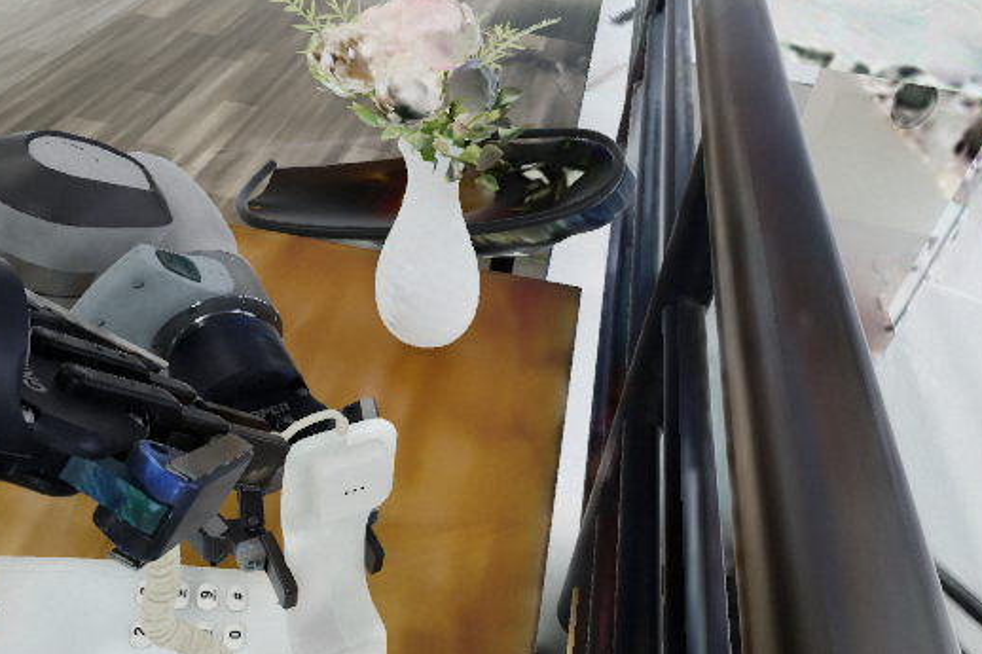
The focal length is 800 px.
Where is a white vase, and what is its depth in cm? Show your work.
Position in the image: (431, 289)
Edges: (386, 237), (473, 252)
Apparent size = sqrt((473 - 386)**2 + (252 - 237)**2) = 88 px
Actual size ~ 8.2 cm
Depth = focal length * actual size / apparent size = 800 * 8.2 / 88 = 74.5 cm
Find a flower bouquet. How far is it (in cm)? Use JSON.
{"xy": [399, 46], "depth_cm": 62.9}
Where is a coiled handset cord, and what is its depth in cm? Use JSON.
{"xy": [169, 579], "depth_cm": 31.8}
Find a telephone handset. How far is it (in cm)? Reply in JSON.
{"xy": [321, 514], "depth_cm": 36.5}
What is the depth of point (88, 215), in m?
0.467
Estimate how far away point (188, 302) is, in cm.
47.9
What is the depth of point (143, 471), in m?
0.225
